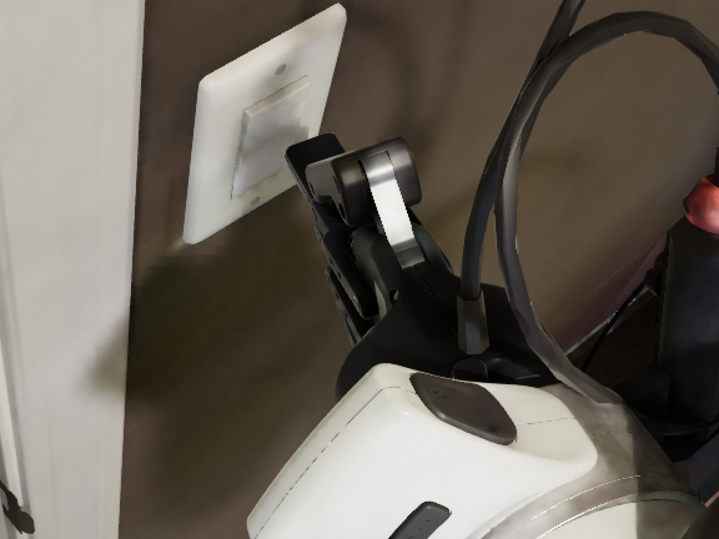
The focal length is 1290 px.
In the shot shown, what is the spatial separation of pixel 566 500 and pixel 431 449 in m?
0.041

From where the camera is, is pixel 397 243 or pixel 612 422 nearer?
pixel 612 422

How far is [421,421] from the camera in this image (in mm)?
326

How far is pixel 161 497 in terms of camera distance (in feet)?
2.890

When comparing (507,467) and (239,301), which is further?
(239,301)

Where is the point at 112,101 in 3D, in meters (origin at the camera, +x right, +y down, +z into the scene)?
(-0.081, -0.055, 0.429)

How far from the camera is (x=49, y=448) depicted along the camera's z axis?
648 mm

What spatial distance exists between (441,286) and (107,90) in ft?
0.412

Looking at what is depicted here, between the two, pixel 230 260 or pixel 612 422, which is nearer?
pixel 612 422

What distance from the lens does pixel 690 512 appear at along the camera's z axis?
353mm

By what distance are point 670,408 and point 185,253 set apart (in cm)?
25.8

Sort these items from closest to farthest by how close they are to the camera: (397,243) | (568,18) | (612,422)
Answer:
(568,18)
(612,422)
(397,243)

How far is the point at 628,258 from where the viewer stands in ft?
5.047

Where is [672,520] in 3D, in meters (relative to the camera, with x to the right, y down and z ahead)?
(0.084, 0.067, 0.343)

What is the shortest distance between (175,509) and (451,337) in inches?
22.89

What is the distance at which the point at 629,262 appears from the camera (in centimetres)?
156.8

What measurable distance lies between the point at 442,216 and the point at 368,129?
216 millimetres

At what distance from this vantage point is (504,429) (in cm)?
34.2

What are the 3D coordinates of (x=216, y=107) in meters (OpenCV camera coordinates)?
(-0.054, -0.061, 0.488)

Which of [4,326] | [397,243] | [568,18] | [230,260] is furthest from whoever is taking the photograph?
[230,260]

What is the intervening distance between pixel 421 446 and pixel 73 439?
36.7 centimetres

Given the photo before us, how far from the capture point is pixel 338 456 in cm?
33.1

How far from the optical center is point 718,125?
1.282 meters
